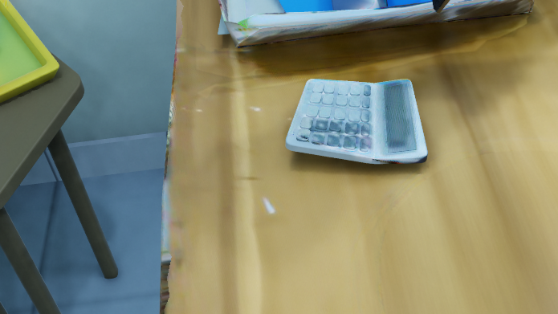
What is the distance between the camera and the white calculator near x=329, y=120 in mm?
715 mm
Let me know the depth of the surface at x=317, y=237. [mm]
653 mm
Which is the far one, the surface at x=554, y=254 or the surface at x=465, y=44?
The surface at x=465, y=44
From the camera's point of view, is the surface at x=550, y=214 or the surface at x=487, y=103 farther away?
The surface at x=487, y=103
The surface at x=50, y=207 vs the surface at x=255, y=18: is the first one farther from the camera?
Yes
